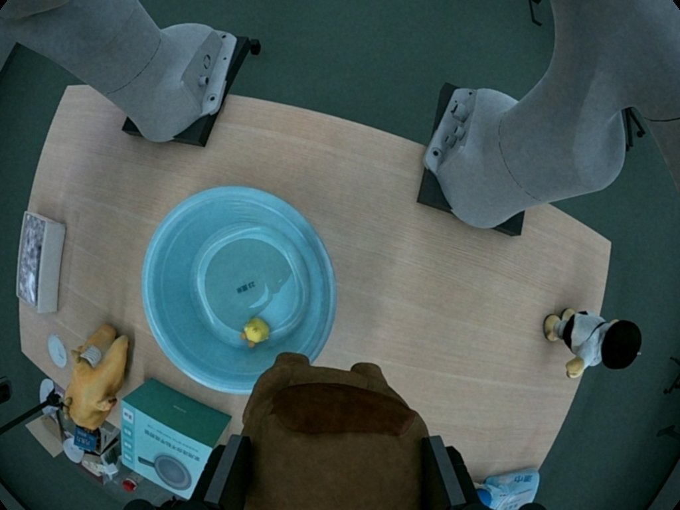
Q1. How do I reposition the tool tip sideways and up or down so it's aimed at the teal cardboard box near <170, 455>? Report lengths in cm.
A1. 24.5 cm to the left and 24.2 cm down

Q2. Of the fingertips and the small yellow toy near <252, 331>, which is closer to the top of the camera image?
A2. the small yellow toy near <252, 331>

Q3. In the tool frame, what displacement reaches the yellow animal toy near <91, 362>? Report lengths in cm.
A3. 36.6 cm to the left, 11.2 cm down and 17.5 cm forward

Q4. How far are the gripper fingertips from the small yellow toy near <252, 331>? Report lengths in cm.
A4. roughly 28.1 cm

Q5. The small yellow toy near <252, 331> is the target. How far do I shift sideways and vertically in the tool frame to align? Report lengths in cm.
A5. 11.3 cm to the left and 6.6 cm down

